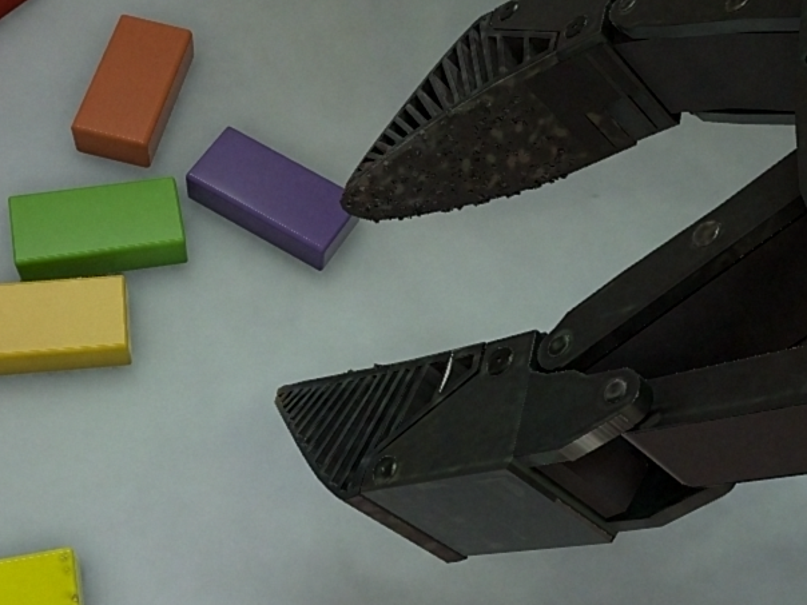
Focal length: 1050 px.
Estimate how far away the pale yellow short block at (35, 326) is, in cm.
36.9
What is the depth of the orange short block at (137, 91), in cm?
39.5
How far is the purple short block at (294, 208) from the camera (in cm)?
39.6
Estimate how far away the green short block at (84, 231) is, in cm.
36.8
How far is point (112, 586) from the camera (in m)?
0.339
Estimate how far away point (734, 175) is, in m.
0.433
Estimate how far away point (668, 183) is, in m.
0.429
